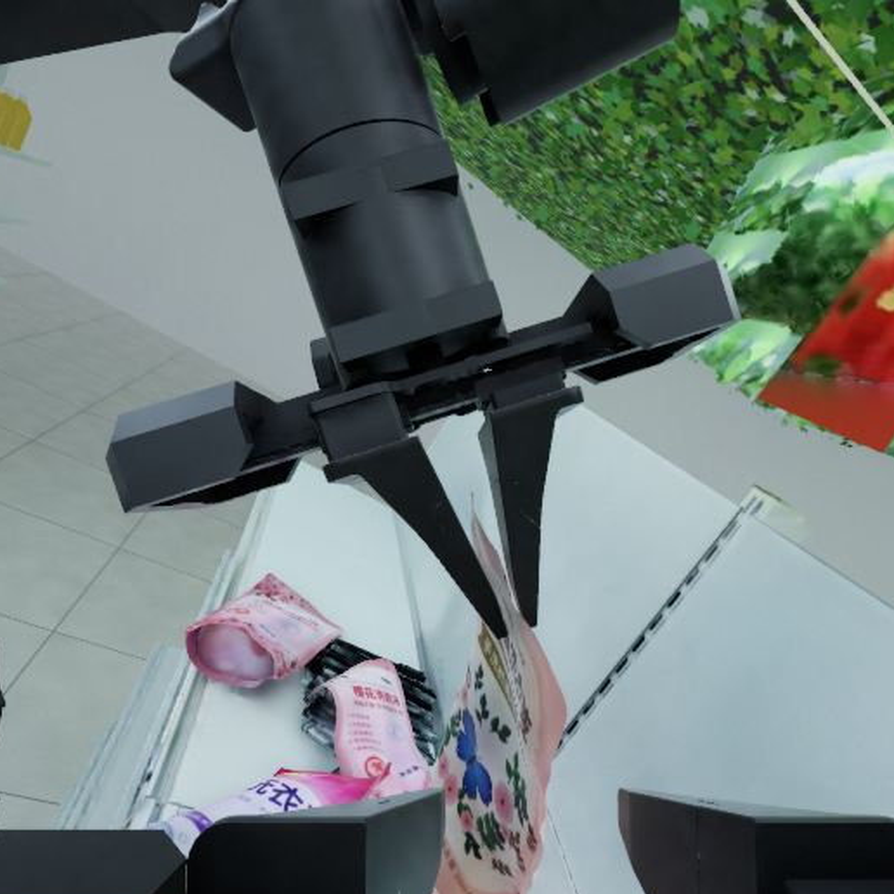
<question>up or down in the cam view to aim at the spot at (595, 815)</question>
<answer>Down, toward the spot at (595, 815).</answer>
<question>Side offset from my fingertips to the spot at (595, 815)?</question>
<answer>7.0cm right.</answer>
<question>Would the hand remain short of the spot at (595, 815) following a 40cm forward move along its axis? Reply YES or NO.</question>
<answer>NO</answer>
